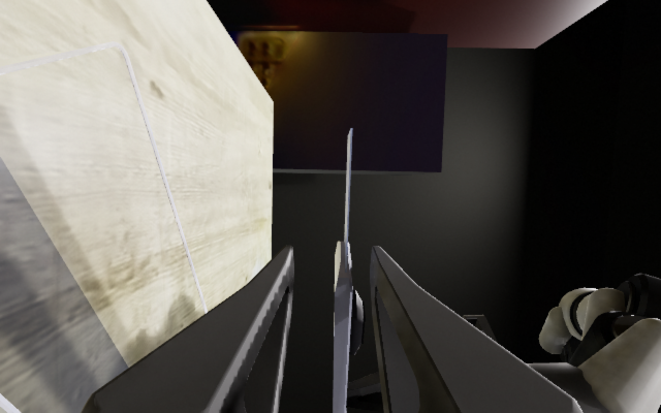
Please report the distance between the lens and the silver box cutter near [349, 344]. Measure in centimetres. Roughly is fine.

14 centimetres

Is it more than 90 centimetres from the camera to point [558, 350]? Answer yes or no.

No

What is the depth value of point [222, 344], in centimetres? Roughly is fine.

6 centimetres

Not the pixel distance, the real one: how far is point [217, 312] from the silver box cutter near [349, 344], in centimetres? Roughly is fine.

9 centimetres

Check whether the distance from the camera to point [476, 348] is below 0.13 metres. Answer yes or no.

Yes

